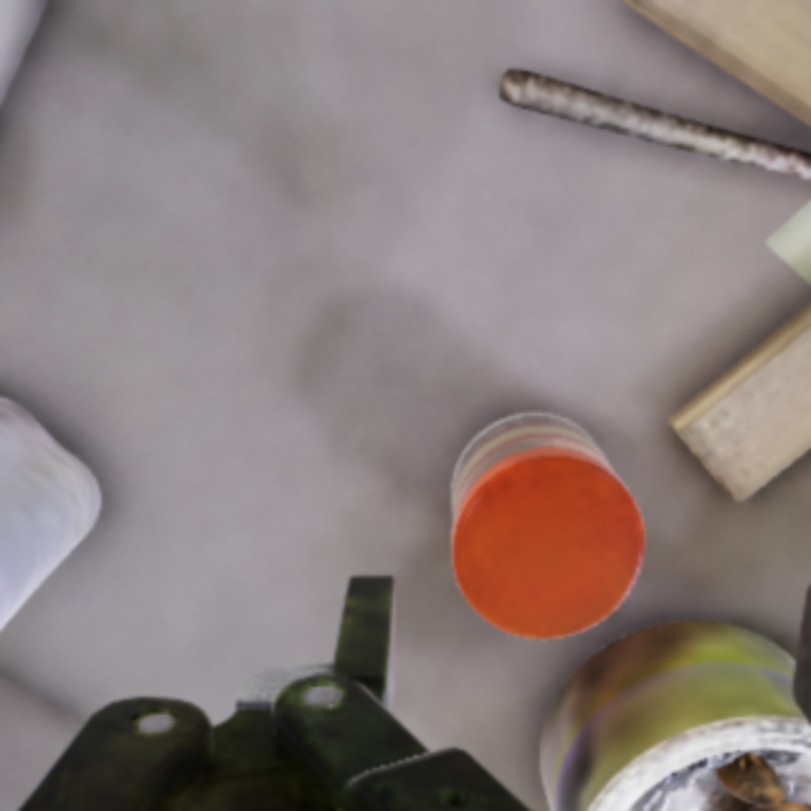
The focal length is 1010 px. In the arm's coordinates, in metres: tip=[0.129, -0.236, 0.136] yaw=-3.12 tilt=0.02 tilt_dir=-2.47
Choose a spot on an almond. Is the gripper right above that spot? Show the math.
Almond: pixel (751, 781)
Going straight down, the gripper lands at: (547, 519)
Offset right in the image ≈ 0.055 m
Offset up in the image ≈ -0.071 m
Image right, in the arm's axes = (cos(yaw), sin(yaw)) = (cos(-3.12), sin(-3.12)) = (-1.000, -0.022)
Image up, in the arm's axes = (-sin(yaw), cos(yaw)) = (0.022, -1.000)
Move = offset right × image right + offset up × image up = 0.055 × (-1.000, -0.022) + (-0.071) × (0.022, -1.000) = (-0.057, 0.070) m
New position = tip + move = (0.129, -0.236) + (-0.057, 0.070) = (0.072, -0.166) m
Length of the move = √((-0.057)² + 0.070²) = 0.090 m
Lined up (within 0.02 m)? 0.090 ≥ 0.02, so no
